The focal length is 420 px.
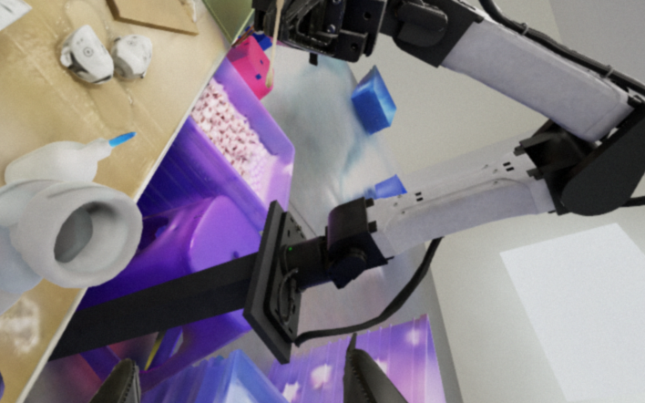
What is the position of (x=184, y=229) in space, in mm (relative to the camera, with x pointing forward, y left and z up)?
(977, 334, -62)

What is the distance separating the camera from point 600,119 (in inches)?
17.25

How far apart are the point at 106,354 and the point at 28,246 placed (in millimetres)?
1077

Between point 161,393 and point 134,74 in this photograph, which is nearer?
point 134,74

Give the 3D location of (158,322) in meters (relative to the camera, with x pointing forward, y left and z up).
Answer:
(0.675, 0.268, -0.190)

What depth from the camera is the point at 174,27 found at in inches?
22.19

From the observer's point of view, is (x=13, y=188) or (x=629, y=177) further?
(x=629, y=177)

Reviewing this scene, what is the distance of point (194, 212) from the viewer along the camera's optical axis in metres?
1.032

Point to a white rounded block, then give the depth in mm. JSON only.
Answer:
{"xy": [136, 56], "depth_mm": 428}

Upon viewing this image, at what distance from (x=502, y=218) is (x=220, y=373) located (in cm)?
83.2

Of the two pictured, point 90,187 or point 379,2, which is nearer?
point 90,187

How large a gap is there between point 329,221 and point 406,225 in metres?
0.108

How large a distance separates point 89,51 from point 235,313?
74.9cm

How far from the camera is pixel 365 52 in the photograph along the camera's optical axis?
0.325 m

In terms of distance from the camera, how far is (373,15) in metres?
0.296

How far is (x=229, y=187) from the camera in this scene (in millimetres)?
1205

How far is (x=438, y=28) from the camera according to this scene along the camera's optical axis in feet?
1.177

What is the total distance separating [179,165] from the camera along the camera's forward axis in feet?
3.776

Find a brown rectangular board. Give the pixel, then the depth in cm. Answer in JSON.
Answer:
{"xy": [158, 7], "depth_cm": 54.0}
